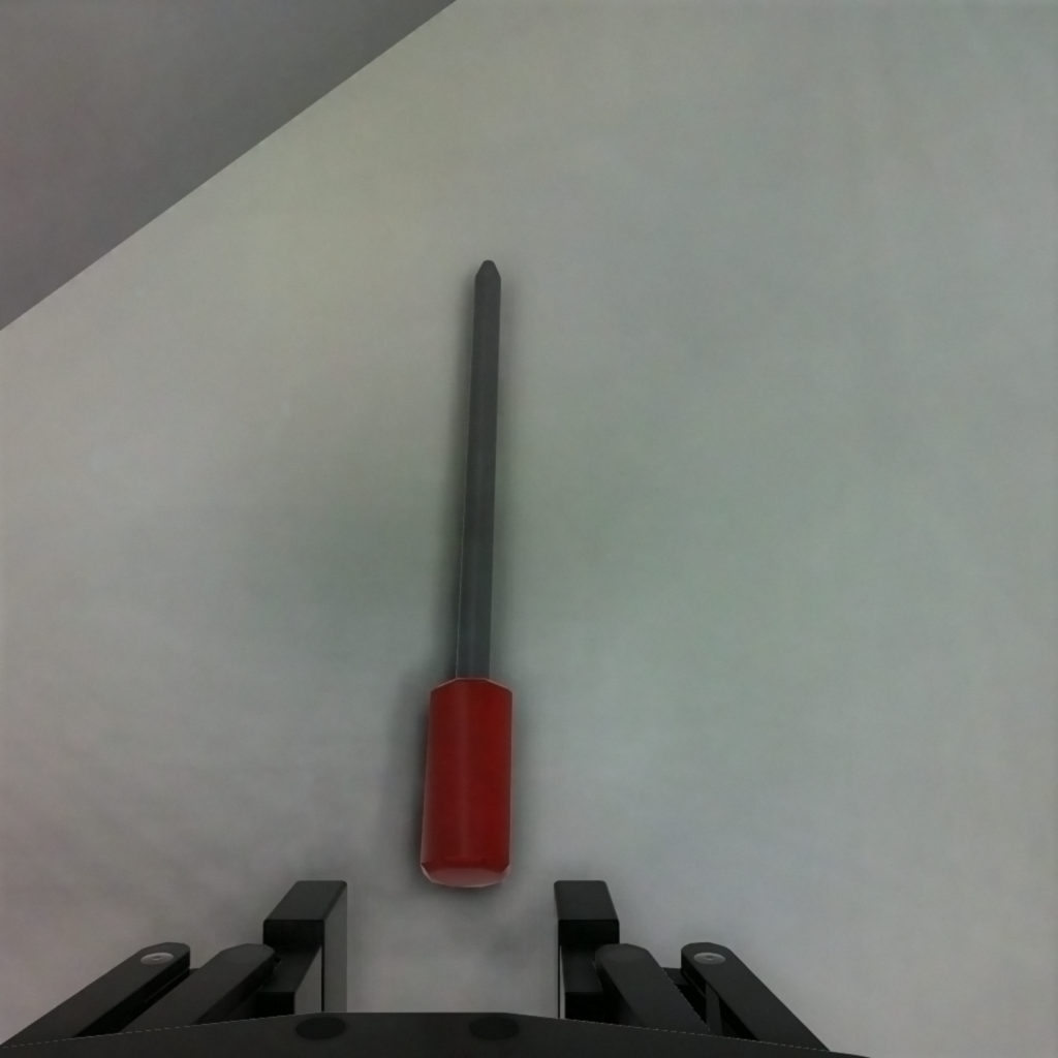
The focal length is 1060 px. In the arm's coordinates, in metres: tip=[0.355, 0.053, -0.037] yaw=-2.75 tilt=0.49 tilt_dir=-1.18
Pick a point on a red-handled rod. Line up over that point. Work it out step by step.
Red-handled rod: at (465, 748)
Going straight down, the gripper lands at: (457, 972)
Offset right in the image ≈ 0.001 m
Offset up in the image ≈ 0.032 m
Image right, in the arm's axes = (cos(yaw), sin(yaw)) = (cos(-2.75), sin(-2.75)) = (-0.924, -0.382)
Image up, in the arm's axes = (-sin(yaw), cos(yaw)) = (0.382, -0.924)
Move = offset right × image right + offset up × image up = 0.001 × (-0.924, -0.382) + 0.032 × (0.382, -0.924) = (0.011, -0.030) m
Goal = tip + move = (0.355, 0.053) + (0.011, -0.030) = (0.366, 0.023) m
Length of the move = √(0.011² + (-0.030)²) = 0.032 m
Lined up before moving (within 0.02 m)? 0.032 ≥ 0.02, so no
